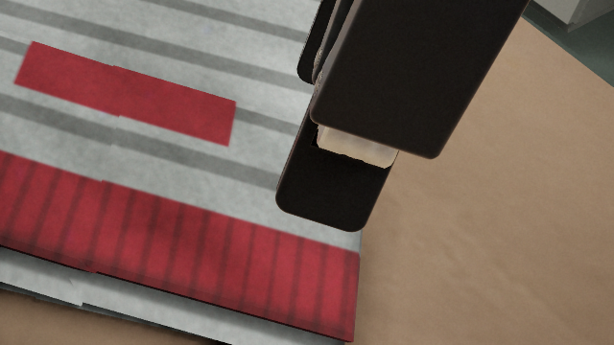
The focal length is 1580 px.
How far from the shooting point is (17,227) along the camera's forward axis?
0.415 meters

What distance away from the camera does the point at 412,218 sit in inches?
19.33

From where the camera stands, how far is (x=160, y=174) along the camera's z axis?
44.6 centimetres

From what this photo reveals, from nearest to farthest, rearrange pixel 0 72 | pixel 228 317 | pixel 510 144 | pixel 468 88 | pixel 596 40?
pixel 468 88 → pixel 228 317 → pixel 0 72 → pixel 510 144 → pixel 596 40

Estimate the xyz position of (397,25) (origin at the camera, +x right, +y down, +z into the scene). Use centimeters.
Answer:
(1.6, -2.7, 28.5)

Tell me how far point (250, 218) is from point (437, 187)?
0.085 m

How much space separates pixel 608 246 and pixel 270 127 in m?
0.120

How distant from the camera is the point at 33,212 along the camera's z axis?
421 millimetres

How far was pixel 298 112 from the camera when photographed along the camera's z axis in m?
0.492

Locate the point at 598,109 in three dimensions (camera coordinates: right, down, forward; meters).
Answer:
(0.105, -0.023, 0.571)

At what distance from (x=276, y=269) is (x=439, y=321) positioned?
0.056 meters

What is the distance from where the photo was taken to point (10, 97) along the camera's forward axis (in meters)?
0.451

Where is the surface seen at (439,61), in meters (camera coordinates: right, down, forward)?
(0.024, -0.020, 0.290)

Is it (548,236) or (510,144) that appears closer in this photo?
(548,236)

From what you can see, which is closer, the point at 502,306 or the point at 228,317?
the point at 228,317

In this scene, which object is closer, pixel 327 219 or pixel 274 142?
pixel 327 219

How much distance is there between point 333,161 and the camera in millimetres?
350

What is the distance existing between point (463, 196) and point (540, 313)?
5.1 cm

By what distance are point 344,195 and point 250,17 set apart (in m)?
0.178

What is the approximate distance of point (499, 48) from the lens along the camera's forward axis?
285 millimetres

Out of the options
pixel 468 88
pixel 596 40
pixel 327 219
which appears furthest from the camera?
pixel 596 40

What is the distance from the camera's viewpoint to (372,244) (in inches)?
18.74

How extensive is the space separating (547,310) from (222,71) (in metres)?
0.125
